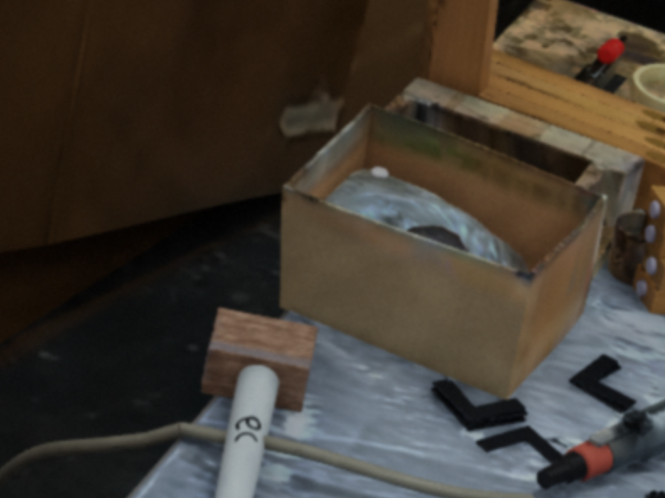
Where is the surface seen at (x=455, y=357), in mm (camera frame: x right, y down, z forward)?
(108, 96, 2649)

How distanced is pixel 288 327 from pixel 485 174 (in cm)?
29.0

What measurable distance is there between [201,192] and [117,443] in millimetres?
1532

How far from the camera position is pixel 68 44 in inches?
139.10

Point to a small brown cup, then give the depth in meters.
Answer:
(632, 254), 2.835 meters

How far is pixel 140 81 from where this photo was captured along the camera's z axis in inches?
147.52

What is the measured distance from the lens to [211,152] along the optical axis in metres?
4.03

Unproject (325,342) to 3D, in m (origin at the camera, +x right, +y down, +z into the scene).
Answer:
(-0.006, 0.084, 2.677)

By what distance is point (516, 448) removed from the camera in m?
2.59

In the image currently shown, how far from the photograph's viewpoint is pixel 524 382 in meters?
2.68

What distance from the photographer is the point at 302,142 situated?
14.057 feet

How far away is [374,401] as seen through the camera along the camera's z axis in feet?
8.56

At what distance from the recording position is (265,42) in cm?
404.5
